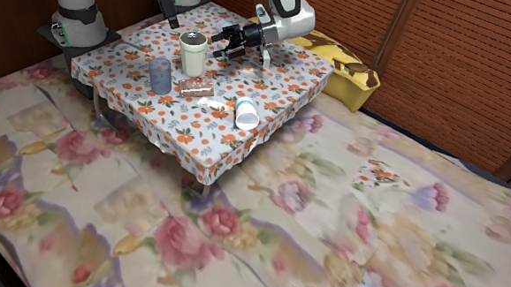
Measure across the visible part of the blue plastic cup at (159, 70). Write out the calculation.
Real size ≈ 11.8 cm
Edges: (158, 57), (162, 95)
Apparent size = sqrt((162 - 158)^2 + (95 - 57)^2) = 38 px
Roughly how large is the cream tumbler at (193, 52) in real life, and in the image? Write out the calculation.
Real size ≈ 15.0 cm
Edges: (193, 31), (193, 77)
Apparent size = 77 - 31 = 46 px
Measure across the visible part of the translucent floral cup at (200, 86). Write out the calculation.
Real size ≈ 10.7 cm
Edges: (178, 88), (213, 85)
Apparent size = sqrt((213 - 178)^2 + (88 - 85)^2) = 35 px
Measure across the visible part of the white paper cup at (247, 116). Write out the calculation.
Real size ≈ 9.9 cm
Edges: (247, 97), (247, 129)
Apparent size = 129 - 97 = 32 px
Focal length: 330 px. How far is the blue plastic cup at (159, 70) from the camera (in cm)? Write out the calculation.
Distance = focal length * real size / apparent size = 330 * 11.8 / 38 = 102.5 cm
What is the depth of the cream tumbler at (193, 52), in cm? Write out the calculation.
Distance = focal length * real size / apparent size = 330 * 15.0 / 46 = 107.6 cm
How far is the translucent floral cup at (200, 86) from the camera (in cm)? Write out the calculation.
Distance = focal length * real size / apparent size = 330 * 10.7 / 35 = 100.9 cm
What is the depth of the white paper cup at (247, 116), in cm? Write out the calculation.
Distance = focal length * real size / apparent size = 330 * 9.9 / 32 = 102.1 cm
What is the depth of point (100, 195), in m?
1.054
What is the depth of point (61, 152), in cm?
115.5
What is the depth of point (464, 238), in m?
1.113
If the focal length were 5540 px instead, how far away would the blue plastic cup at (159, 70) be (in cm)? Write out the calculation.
Distance = focal length * real size / apparent size = 5540 * 11.8 / 38 = 1720.3 cm
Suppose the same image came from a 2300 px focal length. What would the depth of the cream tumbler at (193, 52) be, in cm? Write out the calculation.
Distance = focal length * real size / apparent size = 2300 * 15.0 / 46 = 750.0 cm
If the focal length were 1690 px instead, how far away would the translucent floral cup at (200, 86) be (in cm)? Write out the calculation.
Distance = focal length * real size / apparent size = 1690 * 10.7 / 35 = 516.7 cm
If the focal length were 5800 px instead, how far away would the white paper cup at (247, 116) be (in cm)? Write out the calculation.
Distance = focal length * real size / apparent size = 5800 * 9.9 / 32 = 1794.4 cm
